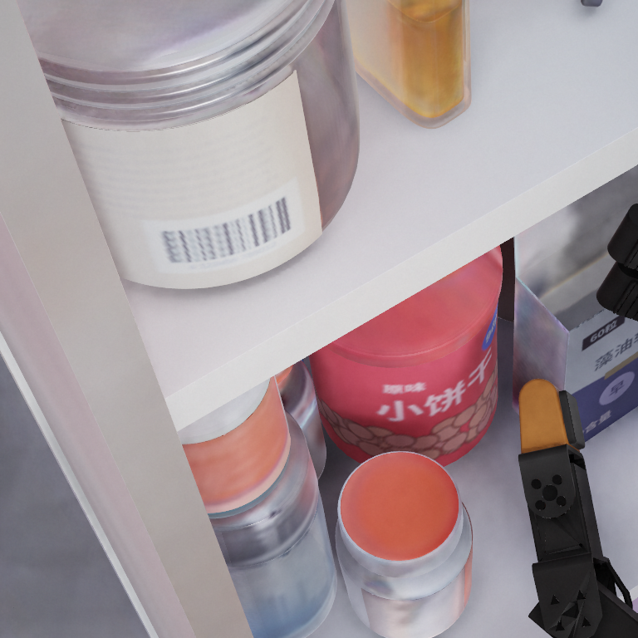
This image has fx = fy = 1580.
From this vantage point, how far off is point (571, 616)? approx. 592 mm
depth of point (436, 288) approx. 690 mm
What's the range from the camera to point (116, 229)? approx. 382 mm
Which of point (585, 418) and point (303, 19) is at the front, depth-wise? point (303, 19)
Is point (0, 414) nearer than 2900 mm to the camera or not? yes
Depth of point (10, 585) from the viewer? approx. 1710 mm
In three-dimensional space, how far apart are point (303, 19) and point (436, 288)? approx. 354 mm
